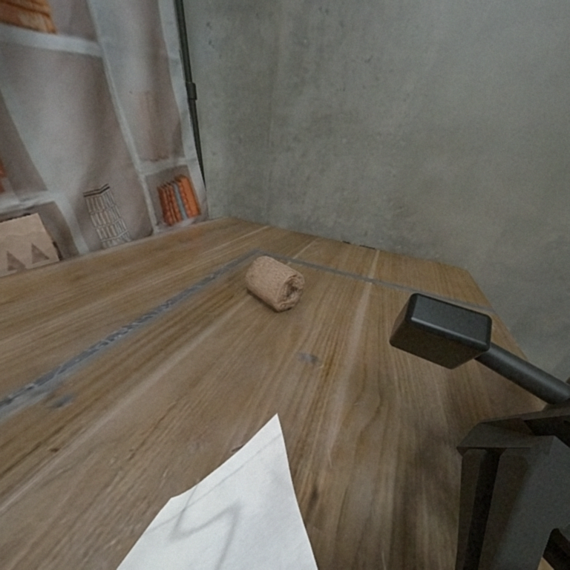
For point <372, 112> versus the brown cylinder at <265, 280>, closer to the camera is the brown cylinder at <265, 280>.
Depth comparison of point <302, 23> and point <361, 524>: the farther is point <302, 23>.
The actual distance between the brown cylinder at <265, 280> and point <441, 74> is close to 57.1 cm.
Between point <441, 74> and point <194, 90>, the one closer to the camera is point <441, 74>.
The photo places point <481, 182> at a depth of 52.9 cm.
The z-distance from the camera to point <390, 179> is 59.3 cm.
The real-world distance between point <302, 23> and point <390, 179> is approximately 40.7 cm.
